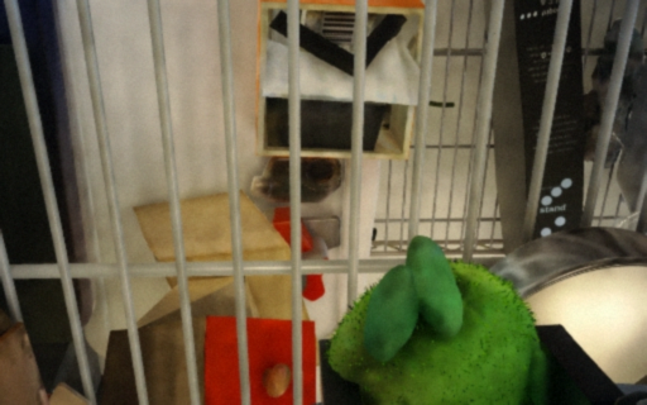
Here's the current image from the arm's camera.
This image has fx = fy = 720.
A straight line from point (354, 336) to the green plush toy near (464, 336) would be 2.2 cm long.
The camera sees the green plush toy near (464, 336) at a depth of 13.9 cm.
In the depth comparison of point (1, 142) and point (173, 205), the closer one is point (173, 205).
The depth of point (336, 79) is 59.2 cm.
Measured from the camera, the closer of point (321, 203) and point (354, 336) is point (354, 336).
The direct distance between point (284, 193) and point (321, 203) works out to 4.6 cm.
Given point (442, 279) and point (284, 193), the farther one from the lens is point (284, 193).
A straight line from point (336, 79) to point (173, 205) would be 37.3 cm long.
